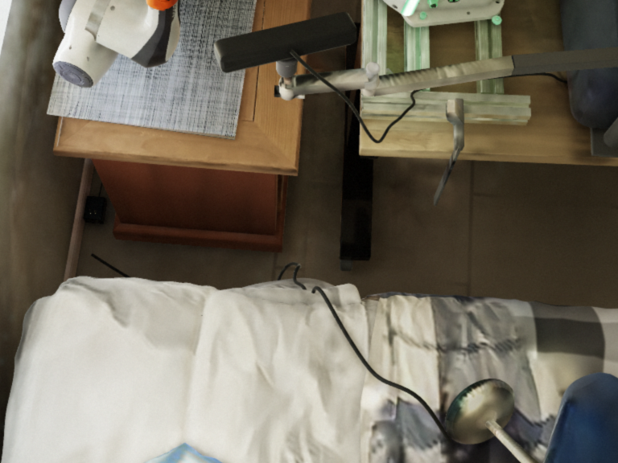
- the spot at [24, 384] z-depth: 1.49m
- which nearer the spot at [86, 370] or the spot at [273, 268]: the spot at [86, 370]
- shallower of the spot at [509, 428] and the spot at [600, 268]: the spot at [509, 428]
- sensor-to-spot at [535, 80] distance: 1.60m
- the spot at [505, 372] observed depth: 1.51m
